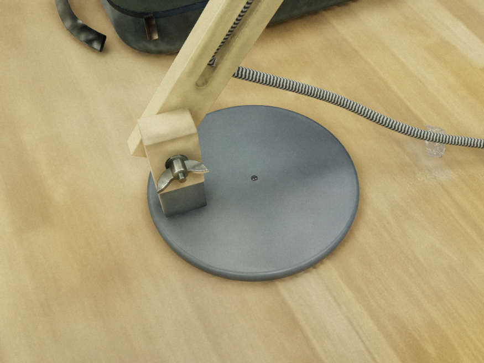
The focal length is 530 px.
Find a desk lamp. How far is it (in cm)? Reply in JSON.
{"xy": [282, 223], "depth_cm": 35.7}
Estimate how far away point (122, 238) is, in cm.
35.8
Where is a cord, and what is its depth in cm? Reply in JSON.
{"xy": [437, 146], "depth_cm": 38.5}
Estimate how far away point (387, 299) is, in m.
0.341
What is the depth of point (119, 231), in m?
0.360
